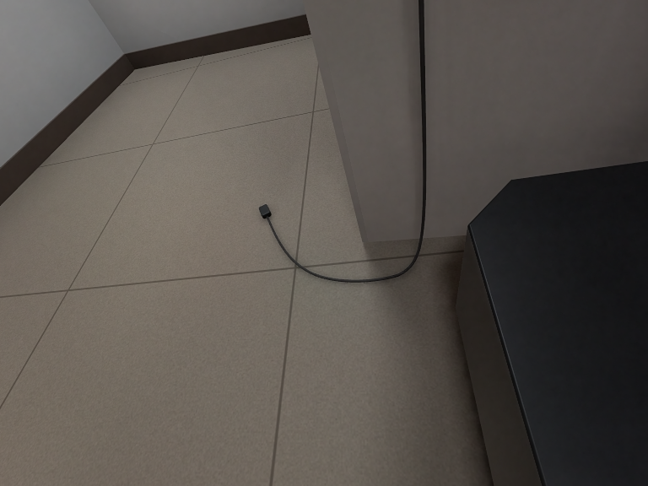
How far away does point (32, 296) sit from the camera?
85.7 cm

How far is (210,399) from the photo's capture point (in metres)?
0.58

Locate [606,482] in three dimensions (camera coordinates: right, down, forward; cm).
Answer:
(19.0, 16.1, 22.5)

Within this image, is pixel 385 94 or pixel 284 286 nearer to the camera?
pixel 385 94

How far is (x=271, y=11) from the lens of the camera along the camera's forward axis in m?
1.43

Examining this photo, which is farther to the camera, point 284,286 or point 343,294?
point 284,286

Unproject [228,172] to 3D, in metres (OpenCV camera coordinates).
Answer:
(-0.282, -0.208, 0.984)

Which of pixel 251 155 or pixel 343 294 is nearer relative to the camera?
pixel 343 294

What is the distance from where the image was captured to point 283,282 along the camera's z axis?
0.70m

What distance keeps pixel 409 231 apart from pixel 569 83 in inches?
13.22

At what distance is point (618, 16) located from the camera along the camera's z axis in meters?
0.35

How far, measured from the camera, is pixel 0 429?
2.116 feet

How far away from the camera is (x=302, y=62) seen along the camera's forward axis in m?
1.32

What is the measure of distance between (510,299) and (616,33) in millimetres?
322

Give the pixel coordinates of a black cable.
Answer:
[265, 209]

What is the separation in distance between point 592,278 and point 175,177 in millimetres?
1041

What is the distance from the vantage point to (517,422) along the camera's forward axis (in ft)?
0.90

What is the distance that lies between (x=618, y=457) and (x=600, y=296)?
0.419 feet
